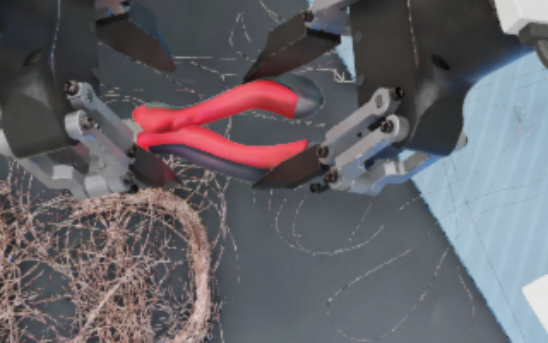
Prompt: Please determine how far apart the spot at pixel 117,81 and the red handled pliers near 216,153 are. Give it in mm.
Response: 185

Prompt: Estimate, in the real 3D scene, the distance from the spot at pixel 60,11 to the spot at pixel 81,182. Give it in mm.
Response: 71

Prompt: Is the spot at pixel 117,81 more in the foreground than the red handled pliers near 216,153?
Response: No.

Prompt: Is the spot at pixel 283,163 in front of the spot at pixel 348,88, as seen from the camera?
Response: Yes.

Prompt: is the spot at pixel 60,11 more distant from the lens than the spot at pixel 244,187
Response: No.

